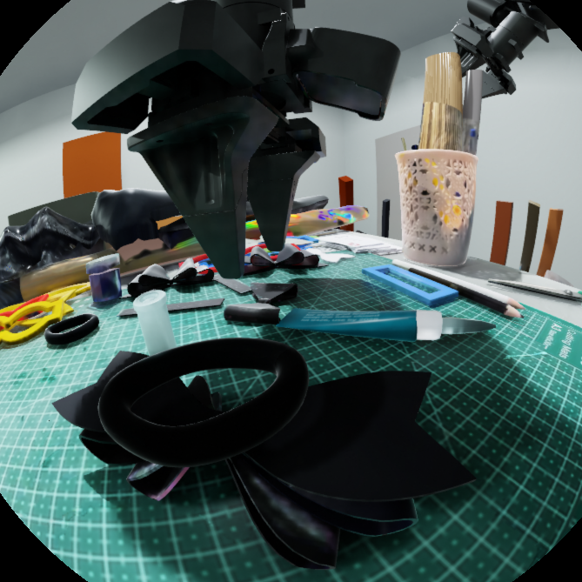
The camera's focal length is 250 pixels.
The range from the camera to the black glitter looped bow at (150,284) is 18.6 cm.
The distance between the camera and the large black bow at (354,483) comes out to 3.2 cm.
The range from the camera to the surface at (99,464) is 4.9 cm.
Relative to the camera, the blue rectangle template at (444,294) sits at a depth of 14.7 cm.
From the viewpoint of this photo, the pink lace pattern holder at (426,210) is 22.0 cm away.
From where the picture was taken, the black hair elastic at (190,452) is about 3.1 cm away.
